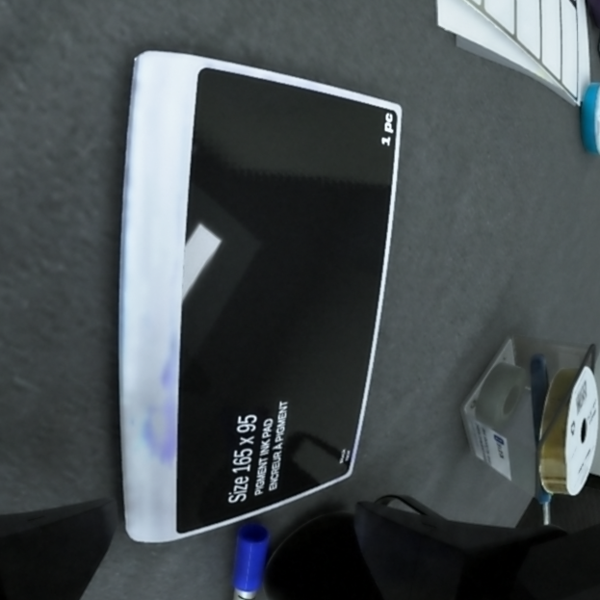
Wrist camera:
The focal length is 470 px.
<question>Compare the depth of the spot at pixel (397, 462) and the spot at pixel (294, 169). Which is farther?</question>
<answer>spot at pixel (397, 462)</answer>
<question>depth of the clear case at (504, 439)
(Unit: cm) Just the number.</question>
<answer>30.7</answer>
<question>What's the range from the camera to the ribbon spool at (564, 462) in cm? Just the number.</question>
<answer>27.6</answer>
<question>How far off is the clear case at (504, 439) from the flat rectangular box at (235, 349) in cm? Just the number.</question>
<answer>23.3</answer>
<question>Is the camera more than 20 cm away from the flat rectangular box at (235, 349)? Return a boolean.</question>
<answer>False</answer>
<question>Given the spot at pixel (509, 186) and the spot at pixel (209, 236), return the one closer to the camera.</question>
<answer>spot at pixel (209, 236)</answer>
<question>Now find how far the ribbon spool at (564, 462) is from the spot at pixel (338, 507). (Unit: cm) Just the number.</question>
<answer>15.7</answer>
